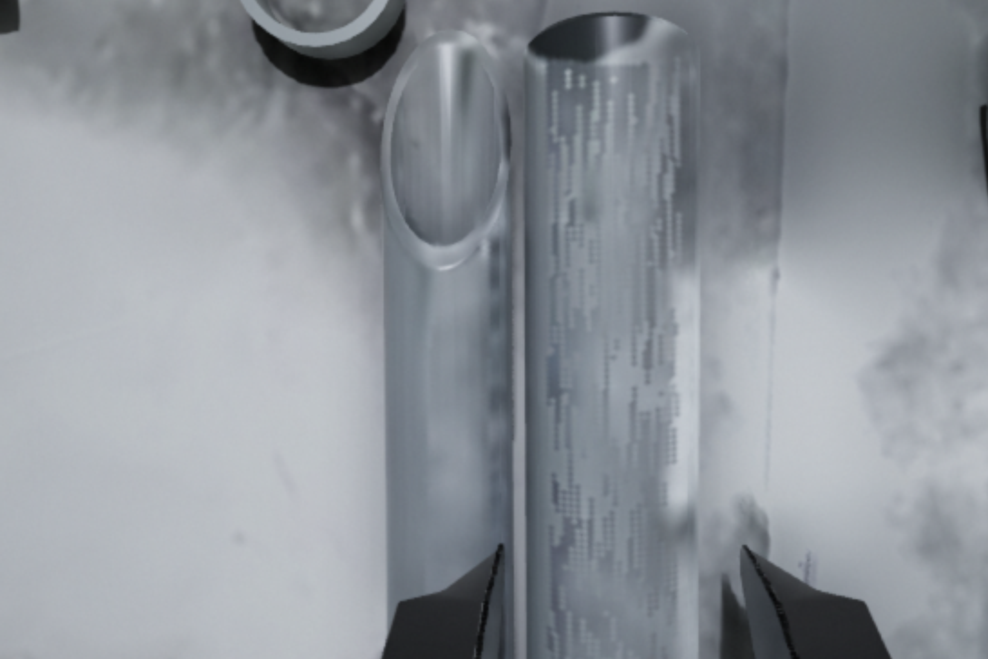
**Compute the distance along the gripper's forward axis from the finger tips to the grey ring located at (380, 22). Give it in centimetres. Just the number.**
3.4

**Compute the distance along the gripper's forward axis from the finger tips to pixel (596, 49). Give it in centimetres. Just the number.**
1.3

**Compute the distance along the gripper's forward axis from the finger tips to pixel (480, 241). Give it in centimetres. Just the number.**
1.6

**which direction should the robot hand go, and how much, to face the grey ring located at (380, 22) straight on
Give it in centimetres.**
left: 3.9, up: 8.0

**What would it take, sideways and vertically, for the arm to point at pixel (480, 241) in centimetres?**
left: 2.2, up: 4.7

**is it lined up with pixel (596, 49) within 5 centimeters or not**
no

